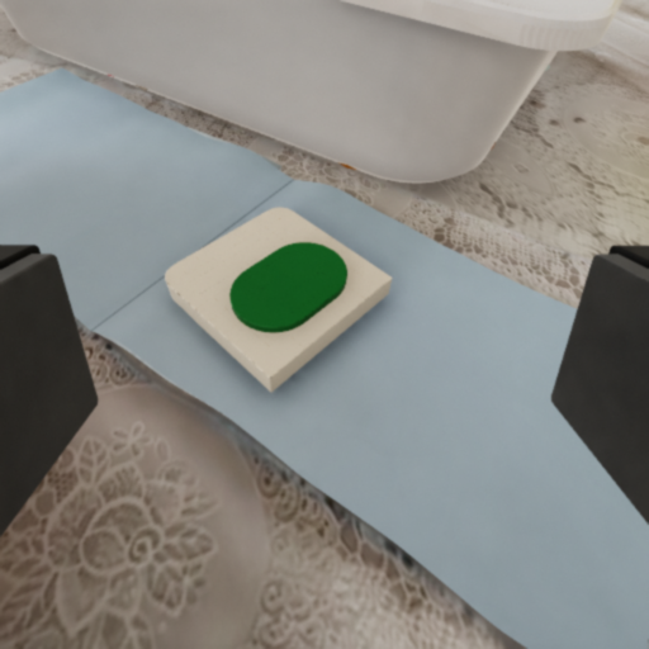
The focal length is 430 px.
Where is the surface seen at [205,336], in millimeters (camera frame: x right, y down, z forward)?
(-44, 4, 160)

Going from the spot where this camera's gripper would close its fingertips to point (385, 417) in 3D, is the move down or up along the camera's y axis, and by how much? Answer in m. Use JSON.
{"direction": "down", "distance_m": 0.031}

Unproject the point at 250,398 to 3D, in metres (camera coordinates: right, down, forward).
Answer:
(-0.026, 0.026, 0.148)

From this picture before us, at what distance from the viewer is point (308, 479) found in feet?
0.44

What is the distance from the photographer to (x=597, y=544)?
12.4cm

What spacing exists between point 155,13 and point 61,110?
0.08 metres

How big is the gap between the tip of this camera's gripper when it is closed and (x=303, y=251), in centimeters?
10.6

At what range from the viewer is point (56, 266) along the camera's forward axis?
61 millimetres

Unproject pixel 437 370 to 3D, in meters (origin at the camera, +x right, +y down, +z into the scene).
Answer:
(0.042, 0.017, 0.160)

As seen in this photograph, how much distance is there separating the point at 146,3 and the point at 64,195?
11.1 cm

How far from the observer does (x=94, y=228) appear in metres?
0.20

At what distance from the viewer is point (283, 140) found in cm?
25.1

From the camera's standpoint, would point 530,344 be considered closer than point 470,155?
Yes

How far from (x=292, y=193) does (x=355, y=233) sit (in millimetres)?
43

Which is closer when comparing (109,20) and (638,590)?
(638,590)

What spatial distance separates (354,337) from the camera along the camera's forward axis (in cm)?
16.7

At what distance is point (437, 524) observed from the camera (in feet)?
0.41

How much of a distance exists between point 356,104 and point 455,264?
0.09m

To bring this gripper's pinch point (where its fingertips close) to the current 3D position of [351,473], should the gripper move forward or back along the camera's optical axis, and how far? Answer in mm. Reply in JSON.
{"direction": "forward", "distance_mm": 67}

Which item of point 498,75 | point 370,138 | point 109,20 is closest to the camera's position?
point 498,75

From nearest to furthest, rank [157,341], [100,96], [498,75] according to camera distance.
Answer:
[157,341] → [498,75] → [100,96]

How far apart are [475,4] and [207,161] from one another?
144 mm

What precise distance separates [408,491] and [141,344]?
10.5 cm

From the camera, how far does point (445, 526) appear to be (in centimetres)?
12.6

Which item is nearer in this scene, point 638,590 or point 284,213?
point 638,590

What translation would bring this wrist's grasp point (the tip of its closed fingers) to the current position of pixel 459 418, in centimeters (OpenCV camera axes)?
(4.6, 3.1, 8.0)

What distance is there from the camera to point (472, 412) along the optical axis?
15.0cm
